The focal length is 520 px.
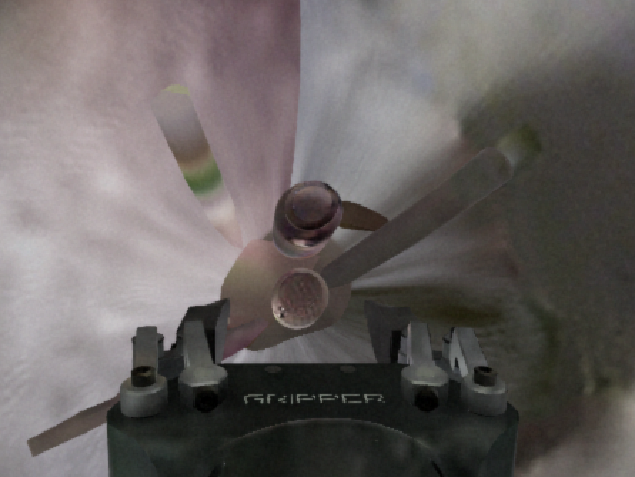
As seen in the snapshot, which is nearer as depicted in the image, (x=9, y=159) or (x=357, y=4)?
(x=9, y=159)

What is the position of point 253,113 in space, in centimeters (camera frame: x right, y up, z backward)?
(-3.4, 6.6, -26.9)

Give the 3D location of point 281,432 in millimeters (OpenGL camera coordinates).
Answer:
(-6, -33, -88)

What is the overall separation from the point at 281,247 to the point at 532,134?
132mm

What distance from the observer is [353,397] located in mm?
124

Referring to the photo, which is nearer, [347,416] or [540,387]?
[347,416]

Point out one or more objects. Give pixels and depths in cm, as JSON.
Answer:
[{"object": "small round-topped cylinder", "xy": [304, 307], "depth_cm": 22.1}]

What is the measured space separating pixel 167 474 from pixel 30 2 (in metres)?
0.147

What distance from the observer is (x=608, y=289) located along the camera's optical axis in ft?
0.704

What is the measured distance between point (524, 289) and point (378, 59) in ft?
0.440

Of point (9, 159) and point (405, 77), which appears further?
point (405, 77)

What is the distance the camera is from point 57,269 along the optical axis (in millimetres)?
213

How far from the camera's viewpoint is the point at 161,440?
0.105 metres

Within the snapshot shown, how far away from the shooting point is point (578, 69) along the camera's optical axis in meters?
0.222

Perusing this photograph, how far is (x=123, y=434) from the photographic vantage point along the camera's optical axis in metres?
0.107

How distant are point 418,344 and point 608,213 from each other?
13.1 centimetres

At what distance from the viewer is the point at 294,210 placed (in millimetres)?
219

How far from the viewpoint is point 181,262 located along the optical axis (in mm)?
266
